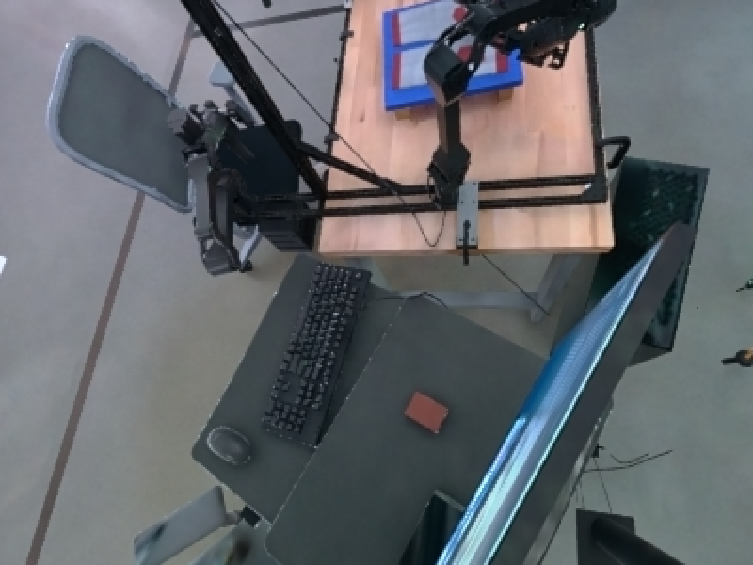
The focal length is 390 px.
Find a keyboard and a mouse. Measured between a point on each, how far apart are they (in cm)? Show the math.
Keyboard: pixel (313, 334), depth: about 96.6 cm
Mouse: pixel (240, 452), depth: about 91.5 cm
Offset in the image plane: about 31.8 cm
Depth offset = 96.6 - 91.5 = 5.1 cm
Total distance = sqrt(offset in the image plane^2 + depth offset^2) = sqrt(31.8^2 + 5.1^2) = 32.2 cm
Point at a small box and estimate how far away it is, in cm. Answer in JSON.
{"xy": [424, 411], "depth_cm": 76.3}
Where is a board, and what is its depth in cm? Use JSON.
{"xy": [401, 98], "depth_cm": 109.7}
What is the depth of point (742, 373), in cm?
149.5
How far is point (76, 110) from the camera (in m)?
1.30
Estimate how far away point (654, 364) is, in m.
1.57
